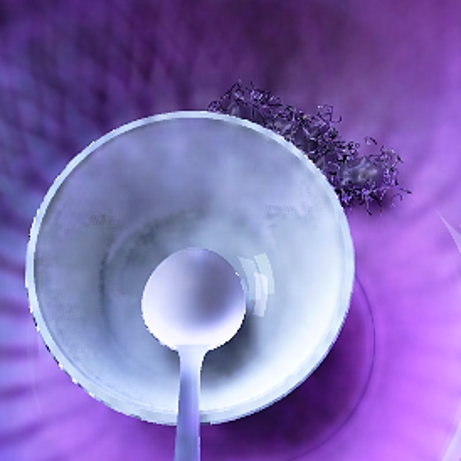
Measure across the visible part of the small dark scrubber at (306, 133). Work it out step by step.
Actual size: about 8.0 cm
Endpoints: (236, 82), (386, 191)
Size in pixels = sqrt((386 - 236)^2 + (191 - 82)^2) = 185 px
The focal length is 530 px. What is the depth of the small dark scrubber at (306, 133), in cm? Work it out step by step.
Distance from the camera = focal length * actual size / size in pixels = 530 * 8.0 / 185 = 22.9 cm
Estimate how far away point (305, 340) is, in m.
0.164
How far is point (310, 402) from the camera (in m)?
0.203
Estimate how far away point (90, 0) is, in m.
0.183
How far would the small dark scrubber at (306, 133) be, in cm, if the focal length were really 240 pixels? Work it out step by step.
Distance from the camera = focal length * actual size / size in pixels = 240 * 8.0 / 185 = 10.4 cm
